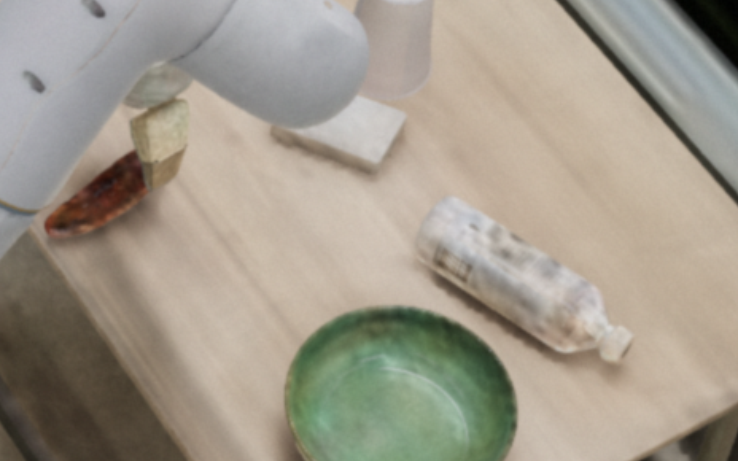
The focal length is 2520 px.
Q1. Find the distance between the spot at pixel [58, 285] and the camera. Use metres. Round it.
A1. 2.8

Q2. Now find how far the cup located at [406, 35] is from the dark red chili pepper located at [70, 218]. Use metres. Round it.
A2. 0.4

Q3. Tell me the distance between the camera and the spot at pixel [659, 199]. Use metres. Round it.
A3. 2.4

